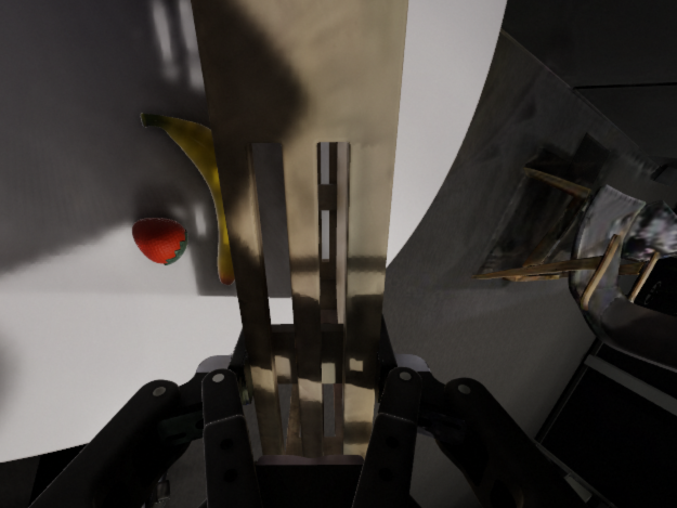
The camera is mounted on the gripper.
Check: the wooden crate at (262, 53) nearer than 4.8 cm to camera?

Nope.

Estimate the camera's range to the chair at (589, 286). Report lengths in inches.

It's about 63.1 in away.

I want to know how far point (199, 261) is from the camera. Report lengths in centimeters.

35.2 cm from the camera.

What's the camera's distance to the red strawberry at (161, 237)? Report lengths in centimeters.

Depth: 28.6 cm.

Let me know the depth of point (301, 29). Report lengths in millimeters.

82 mm, roughly.

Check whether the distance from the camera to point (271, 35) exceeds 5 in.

Nope.

